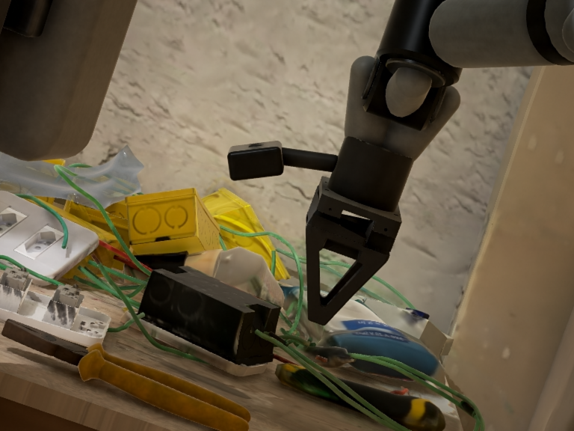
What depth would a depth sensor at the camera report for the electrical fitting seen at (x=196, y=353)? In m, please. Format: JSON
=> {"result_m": 1.98}
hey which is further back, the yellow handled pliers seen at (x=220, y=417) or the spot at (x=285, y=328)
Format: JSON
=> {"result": "spot at (x=285, y=328)"}
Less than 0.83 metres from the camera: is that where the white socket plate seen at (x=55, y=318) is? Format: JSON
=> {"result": false}
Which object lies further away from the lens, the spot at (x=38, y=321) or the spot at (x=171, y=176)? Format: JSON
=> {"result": "spot at (x=171, y=176)"}
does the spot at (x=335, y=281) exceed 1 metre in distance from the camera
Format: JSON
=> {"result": true}
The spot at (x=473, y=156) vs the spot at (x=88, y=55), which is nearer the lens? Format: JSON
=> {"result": "spot at (x=88, y=55)"}
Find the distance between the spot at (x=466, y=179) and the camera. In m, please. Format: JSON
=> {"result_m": 2.43}
